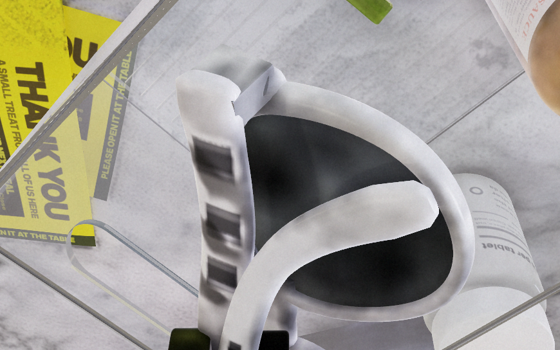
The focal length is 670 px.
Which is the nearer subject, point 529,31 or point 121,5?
point 529,31

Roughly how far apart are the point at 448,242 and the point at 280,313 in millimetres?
45

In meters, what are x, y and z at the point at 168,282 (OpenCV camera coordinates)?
(-0.066, 0.064, 0.395)

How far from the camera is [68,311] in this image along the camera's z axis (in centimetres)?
41.4

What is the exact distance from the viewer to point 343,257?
0.11 metres

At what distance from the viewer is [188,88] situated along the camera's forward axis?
3.35 inches

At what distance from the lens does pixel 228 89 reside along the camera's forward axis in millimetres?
84

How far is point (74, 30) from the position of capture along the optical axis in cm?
31.0

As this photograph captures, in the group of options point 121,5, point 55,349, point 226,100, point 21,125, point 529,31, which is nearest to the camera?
point 226,100

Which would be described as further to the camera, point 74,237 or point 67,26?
point 74,237

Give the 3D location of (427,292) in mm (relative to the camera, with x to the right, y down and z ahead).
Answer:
(23, 19, 107)

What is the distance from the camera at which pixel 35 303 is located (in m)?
0.41

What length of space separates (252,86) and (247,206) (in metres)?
0.02

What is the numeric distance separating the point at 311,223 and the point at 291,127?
1.5 cm

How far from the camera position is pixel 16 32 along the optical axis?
31.1 centimetres

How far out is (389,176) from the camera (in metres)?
0.09

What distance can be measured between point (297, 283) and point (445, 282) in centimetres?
3.2

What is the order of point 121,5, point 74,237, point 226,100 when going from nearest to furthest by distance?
point 226,100 → point 121,5 → point 74,237

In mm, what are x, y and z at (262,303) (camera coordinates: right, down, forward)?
(-3, 19, 101)

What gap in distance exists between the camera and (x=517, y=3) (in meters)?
0.22

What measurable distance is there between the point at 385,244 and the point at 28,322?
37.2cm

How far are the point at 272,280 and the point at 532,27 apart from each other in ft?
0.46

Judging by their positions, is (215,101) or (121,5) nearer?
(215,101)
